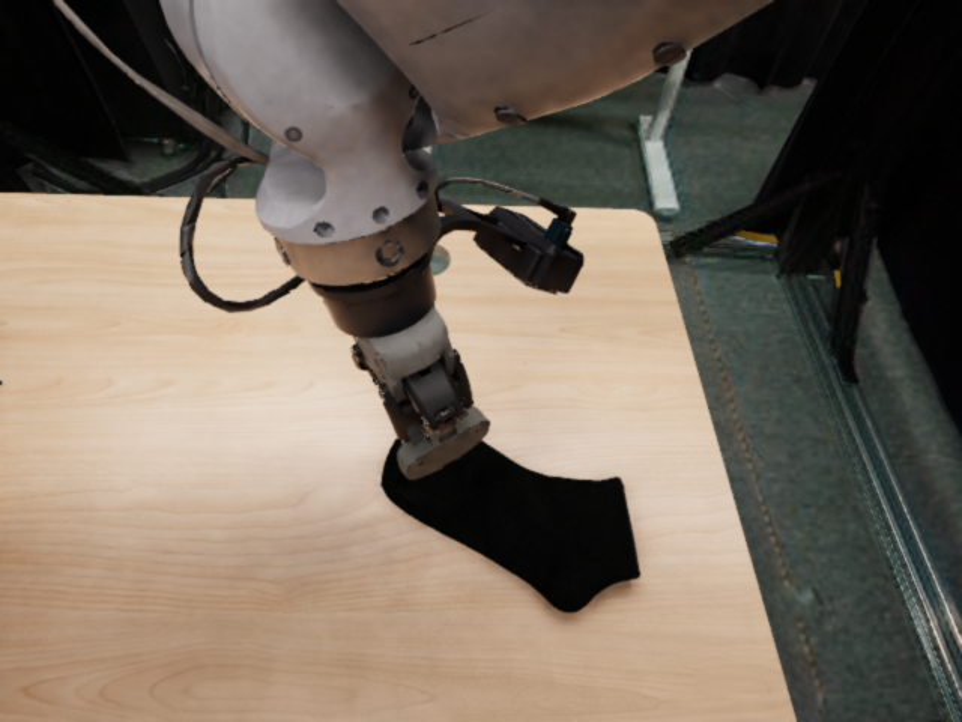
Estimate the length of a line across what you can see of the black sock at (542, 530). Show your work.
Real size ≈ 18.9 cm
Edges: (381, 487), (637, 556)
Apparent size = √((637 − 381)² + (556 − 487)²) = 265 px
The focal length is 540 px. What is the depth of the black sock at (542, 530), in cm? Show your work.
Depth = focal length × real size ÷ apparent size = 540 × 18.9 ÷ 265 = 38.5 cm
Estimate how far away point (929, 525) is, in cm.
108.6
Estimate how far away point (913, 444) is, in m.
1.191
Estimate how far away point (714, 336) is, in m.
1.336
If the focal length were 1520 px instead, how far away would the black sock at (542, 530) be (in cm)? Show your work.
Depth = focal length × real size ÷ apparent size = 1520 × 18.9 ÷ 265 = 108.4 cm
